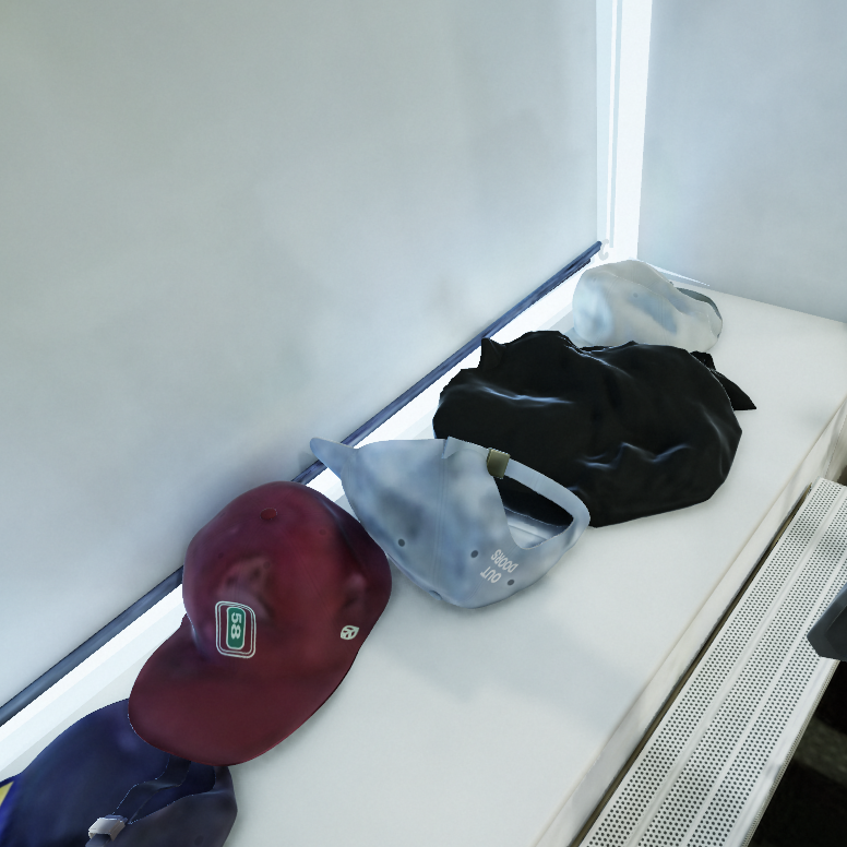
How long is the blue grey cap at column 429, row 489, as best you can tell in cm? Answer in JSON.
Answer:
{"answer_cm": 24.4}
What's the actual width of the dark red cap at column 275, row 583 in cm? Answer in JSON.
Answer:
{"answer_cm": 15.9}
Grasp planning: width of the blue grey cap at column 429, row 489 in cm? Answer in JSON.
Answer:
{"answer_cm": 13.3}
How far away does the blue grey cap at column 429, row 489 sit from the point where this was shot in cm? Answer in JSON.
Answer:
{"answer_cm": 52.3}
